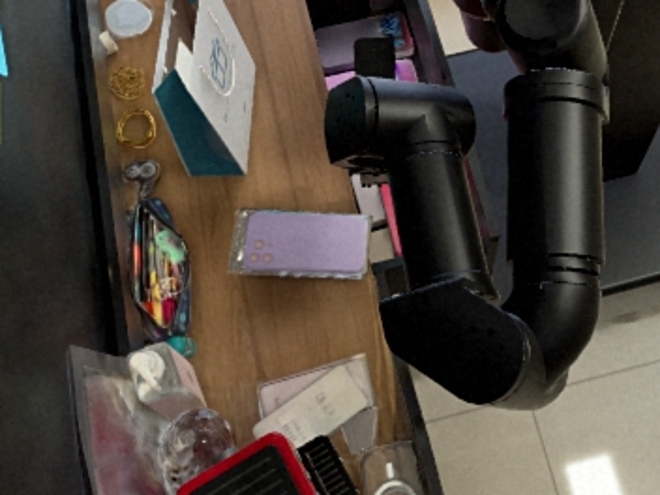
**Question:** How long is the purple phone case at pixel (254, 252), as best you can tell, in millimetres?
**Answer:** 187

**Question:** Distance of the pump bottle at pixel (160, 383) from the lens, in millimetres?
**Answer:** 986

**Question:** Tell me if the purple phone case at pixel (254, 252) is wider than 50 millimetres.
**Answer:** yes

